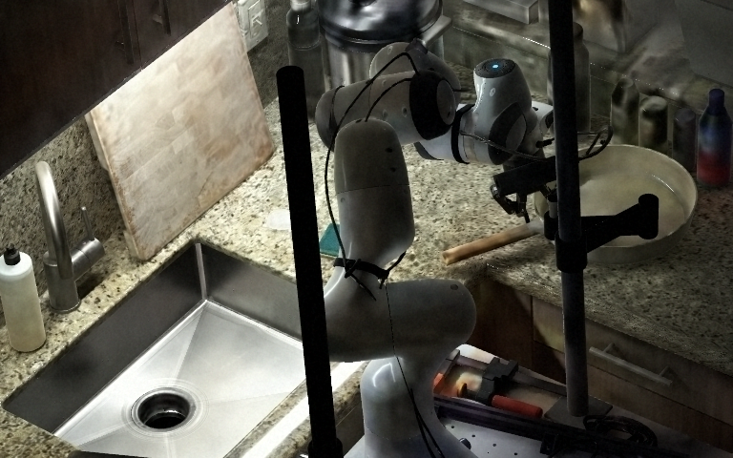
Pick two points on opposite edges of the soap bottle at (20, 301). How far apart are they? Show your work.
Real size ≈ 6.1 cm
Opposite edges: (2, 305), (39, 298)
Size in pixels = √((39 − 2)² + (305 − 298)²) = 38 px
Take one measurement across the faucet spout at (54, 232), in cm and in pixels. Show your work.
Real size ≈ 19.8 cm
Opposite edges: (40, 161), (64, 279)
Size in pixels = √((64 − 40)² + (279 − 161)²) = 120 px
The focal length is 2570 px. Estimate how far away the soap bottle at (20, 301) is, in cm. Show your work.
Depth = focal length × real size / size in pixels = 2570 × 6.1 / 38 = 412.6 cm
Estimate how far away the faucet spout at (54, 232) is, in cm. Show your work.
Depth = focal length × real size / size in pixels = 2570 × 19.8 / 120 = 424.1 cm
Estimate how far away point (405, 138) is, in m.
3.86
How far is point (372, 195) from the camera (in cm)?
376.4
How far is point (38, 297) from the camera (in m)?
4.44
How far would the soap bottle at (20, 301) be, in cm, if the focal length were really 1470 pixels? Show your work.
Depth = focal length × real size / size in pixels = 1470 × 6.1 / 38 = 236.0 cm
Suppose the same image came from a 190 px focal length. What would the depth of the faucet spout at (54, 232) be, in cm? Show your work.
Depth = focal length × real size / size in pixels = 190 × 19.8 / 120 = 31.4 cm
